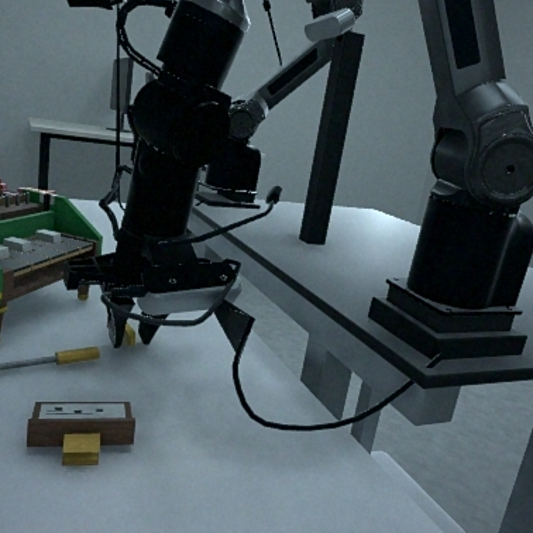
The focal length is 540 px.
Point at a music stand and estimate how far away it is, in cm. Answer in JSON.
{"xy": [50, 422], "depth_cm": 36.9}
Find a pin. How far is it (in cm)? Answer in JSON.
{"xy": [82, 357], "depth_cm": 49.9}
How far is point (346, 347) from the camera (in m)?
0.53
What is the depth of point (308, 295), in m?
0.57
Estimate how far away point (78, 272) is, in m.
0.47
